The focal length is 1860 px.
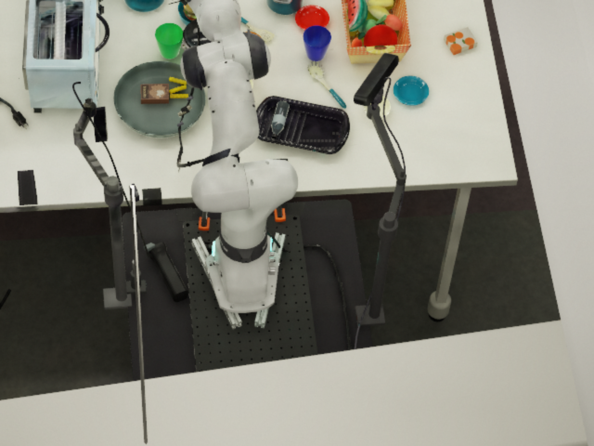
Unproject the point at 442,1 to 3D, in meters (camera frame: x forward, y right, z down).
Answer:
(5.276, 0.412, -0.629)

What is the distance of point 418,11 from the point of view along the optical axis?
525.2cm

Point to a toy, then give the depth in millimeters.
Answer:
(357, 11), 5109 millimeters

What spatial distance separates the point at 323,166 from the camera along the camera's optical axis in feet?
16.246

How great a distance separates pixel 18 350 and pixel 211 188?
136.8cm

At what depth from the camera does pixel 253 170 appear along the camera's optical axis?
438.8 cm

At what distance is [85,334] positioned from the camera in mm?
5535

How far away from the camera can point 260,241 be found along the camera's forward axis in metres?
4.568

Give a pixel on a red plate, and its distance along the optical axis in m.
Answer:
[315, 12], 5.229 m

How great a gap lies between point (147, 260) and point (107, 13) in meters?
0.831

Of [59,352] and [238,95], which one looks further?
[59,352]

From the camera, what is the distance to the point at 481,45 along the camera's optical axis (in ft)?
17.045

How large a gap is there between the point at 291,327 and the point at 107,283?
113.5 centimetres

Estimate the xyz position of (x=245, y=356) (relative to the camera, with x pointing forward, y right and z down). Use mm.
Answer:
(4596, -127, 329)

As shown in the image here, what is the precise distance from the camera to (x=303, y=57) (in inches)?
202.63

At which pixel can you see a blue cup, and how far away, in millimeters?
(321, 40), 5142 millimeters

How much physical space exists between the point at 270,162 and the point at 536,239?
5.279 feet

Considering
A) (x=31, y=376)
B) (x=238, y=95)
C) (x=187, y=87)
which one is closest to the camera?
(x=238, y=95)

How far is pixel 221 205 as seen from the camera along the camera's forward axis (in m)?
4.383

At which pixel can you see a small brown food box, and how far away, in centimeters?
(156, 91), 502.7 centimeters

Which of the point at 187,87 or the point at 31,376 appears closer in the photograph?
the point at 187,87
